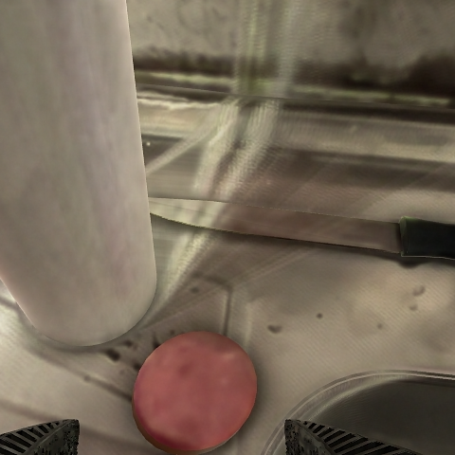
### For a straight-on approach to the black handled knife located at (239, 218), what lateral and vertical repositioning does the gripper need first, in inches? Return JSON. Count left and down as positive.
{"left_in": -1.1, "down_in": -2.8}

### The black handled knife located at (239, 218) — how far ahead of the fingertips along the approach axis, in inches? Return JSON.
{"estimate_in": 2.9}

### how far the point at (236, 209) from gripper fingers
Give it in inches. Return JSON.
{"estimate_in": 4.4}

